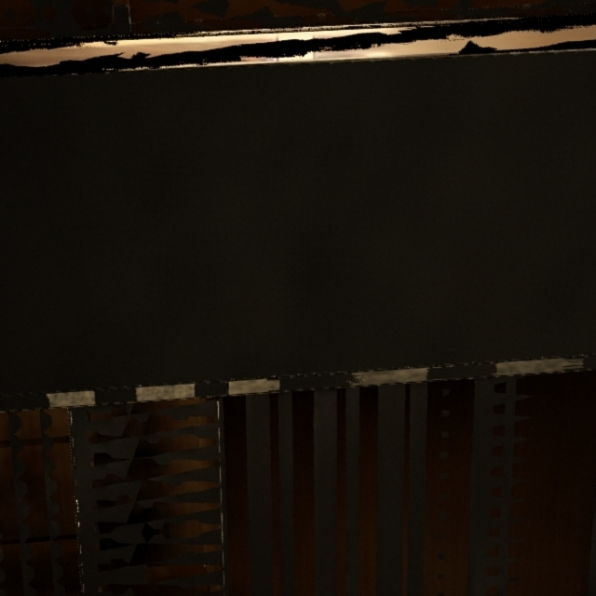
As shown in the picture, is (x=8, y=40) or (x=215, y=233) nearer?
(x=8, y=40)

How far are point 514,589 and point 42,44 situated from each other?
146.7cm

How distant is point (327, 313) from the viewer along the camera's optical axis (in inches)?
117.04

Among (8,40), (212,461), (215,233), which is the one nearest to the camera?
(8,40)

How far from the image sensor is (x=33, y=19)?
2708 millimetres

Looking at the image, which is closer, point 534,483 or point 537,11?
point 537,11

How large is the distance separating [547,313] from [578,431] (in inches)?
11.33

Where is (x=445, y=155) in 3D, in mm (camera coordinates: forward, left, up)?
(2886, -264, 256)

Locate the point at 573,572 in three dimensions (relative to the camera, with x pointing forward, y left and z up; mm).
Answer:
(3305, -565, -563)

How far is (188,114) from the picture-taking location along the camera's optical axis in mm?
2791

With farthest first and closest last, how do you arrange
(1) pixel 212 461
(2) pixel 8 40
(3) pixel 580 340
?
(1) pixel 212 461 > (3) pixel 580 340 > (2) pixel 8 40

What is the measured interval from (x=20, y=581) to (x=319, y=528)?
0.974 m

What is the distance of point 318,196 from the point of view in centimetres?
288.2

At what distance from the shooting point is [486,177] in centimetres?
291.3

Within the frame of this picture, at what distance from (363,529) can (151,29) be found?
1.088 m

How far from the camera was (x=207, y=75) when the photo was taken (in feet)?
9.088

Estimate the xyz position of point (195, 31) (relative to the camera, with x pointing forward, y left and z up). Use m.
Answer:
(2.737, 0.175, 0.453)

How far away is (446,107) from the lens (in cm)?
285.2

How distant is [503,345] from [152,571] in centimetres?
120.7

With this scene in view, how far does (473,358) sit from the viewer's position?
120.12 inches

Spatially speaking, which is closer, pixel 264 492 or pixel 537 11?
pixel 537 11

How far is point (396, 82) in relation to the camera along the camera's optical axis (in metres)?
2.821

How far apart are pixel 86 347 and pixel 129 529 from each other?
39.2 cm
